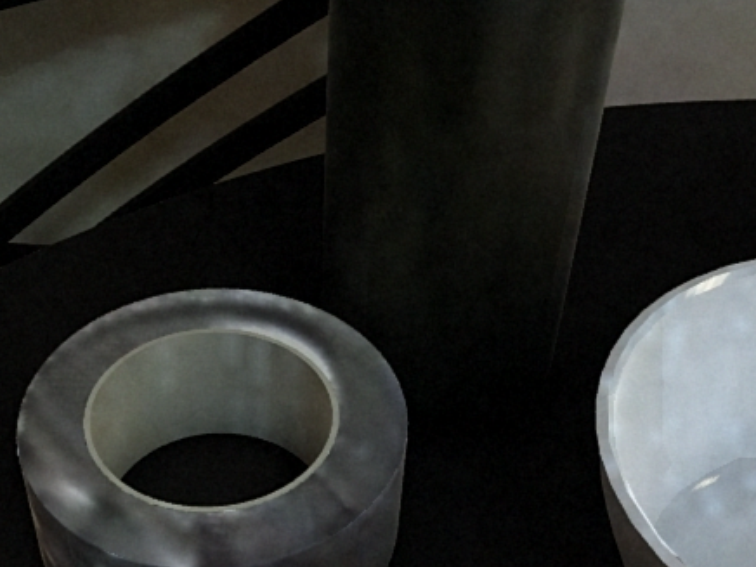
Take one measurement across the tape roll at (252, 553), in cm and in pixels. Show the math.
Actual size ≈ 11.3 cm
Edges: (22, 475), (401, 475)
Size in the image = 401 − 22 = 379 px
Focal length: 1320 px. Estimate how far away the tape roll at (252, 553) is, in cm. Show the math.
Distance = focal length × actual size ÷ size in the image = 1320 × 11.3 ÷ 379 = 39.4 cm
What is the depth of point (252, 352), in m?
0.440
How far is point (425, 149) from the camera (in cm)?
38.3
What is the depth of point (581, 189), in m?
0.414
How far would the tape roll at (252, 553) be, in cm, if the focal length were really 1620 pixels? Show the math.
Distance = focal length × actual size ÷ size in the image = 1620 × 11.3 ÷ 379 = 48.3 cm
